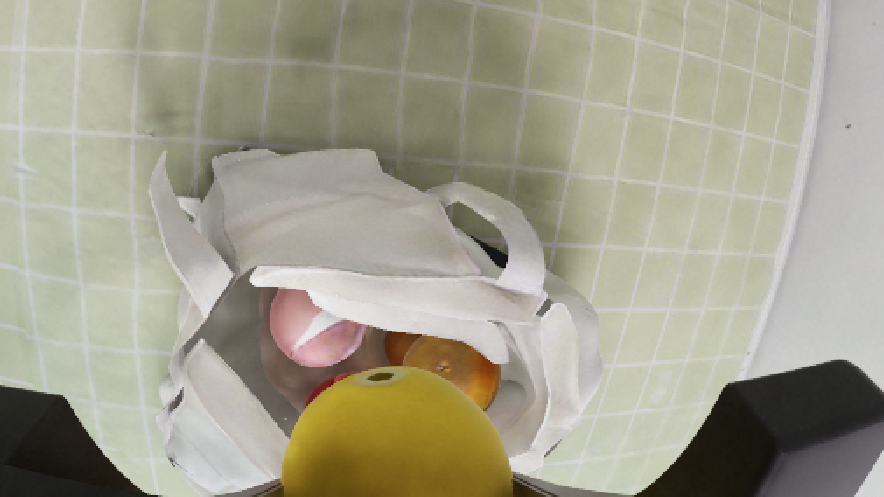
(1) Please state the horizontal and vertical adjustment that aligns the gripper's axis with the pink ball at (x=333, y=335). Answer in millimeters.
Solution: left by 28, then down by 13
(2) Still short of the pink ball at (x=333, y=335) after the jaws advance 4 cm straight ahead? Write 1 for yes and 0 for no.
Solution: 1
